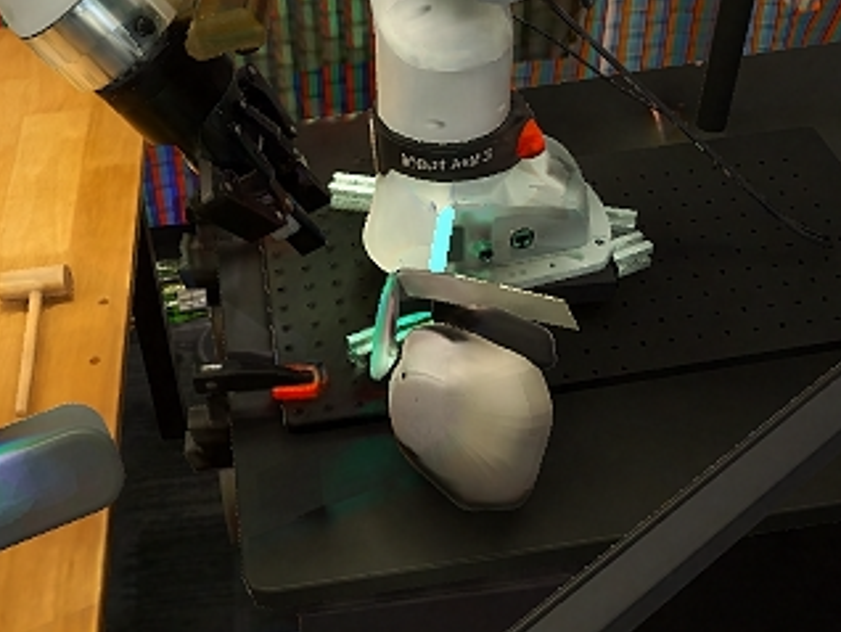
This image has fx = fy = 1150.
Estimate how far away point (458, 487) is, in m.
0.827
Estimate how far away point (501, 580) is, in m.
0.879
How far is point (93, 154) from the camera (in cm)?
131.2
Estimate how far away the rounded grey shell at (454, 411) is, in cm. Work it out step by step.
Real size ≈ 15.2 cm
Opposite edges: (436, 486), (487, 283)
Size in the image = √((487 − 436)² + (486 − 283)²) = 209 px
Depth = focal length × real size ÷ size in the image = 1150 × 15.2 ÷ 209 = 83.6 cm
